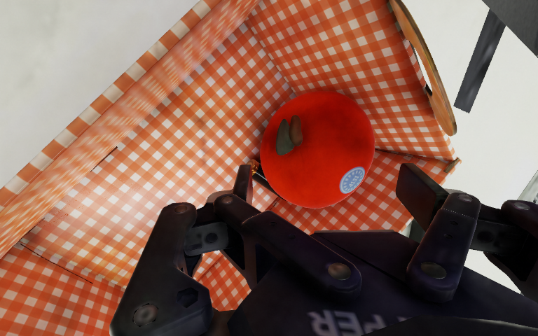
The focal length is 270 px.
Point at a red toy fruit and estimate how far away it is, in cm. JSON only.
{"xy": [318, 132], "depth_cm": 17.0}
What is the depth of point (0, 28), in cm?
14.4
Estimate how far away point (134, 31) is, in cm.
17.0
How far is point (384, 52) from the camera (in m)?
0.148
